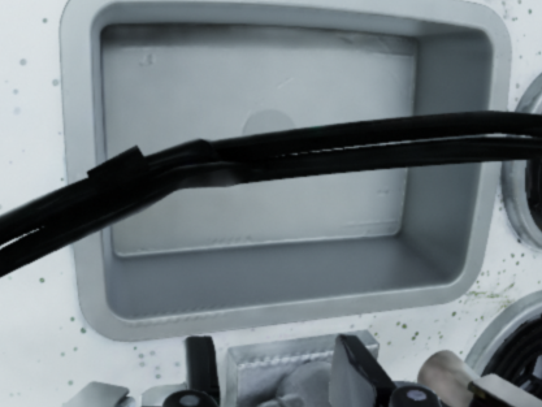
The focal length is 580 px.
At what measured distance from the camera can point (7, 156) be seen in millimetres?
245

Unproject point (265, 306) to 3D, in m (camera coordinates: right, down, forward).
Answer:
(-0.003, 0.057, 0.315)

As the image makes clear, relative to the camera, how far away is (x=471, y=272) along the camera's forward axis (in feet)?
1.188

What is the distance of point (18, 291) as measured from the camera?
0.865ft

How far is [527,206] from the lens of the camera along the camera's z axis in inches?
13.80

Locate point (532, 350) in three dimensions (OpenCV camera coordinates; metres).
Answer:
(0.199, 0.101, 0.394)

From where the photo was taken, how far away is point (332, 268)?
1.181 ft

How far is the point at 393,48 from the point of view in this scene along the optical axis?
373 mm

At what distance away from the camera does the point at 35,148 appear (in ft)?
0.818

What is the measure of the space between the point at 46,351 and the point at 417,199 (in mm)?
263

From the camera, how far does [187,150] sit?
0.069 m

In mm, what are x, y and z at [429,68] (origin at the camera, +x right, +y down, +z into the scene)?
(106, -92, 371)

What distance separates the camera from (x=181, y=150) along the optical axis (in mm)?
69

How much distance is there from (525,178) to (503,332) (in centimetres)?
10.8
